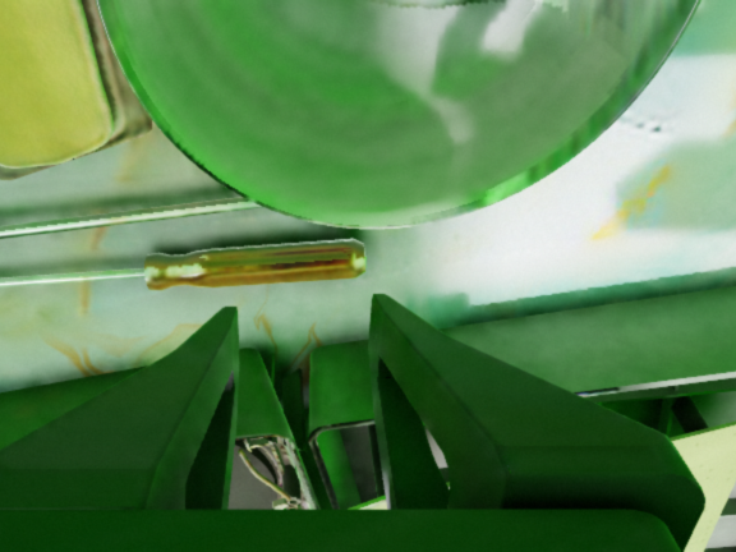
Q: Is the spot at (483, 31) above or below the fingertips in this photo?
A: above
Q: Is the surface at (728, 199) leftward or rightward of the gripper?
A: right
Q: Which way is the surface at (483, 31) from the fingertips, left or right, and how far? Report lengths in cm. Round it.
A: right 5 centimetres
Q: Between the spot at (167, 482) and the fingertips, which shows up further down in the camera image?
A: the spot at (167, 482)
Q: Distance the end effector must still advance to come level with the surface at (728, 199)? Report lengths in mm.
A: 93 millimetres
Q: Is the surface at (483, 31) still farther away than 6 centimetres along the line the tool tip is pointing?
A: yes
